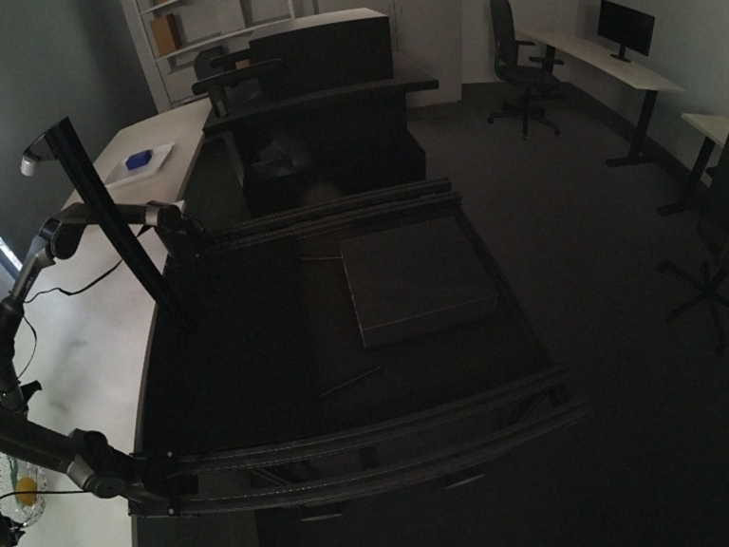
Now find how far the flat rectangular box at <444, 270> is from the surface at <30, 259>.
roughly 802 mm
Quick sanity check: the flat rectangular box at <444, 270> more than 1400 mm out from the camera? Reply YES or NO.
NO
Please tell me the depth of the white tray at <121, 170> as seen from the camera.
roughly 1350 mm
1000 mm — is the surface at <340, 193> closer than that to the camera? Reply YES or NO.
NO
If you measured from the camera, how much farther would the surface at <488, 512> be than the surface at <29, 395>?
roughly 487 mm
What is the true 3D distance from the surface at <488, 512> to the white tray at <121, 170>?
roughly 2057 mm
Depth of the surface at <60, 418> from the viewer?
roughly 561 mm
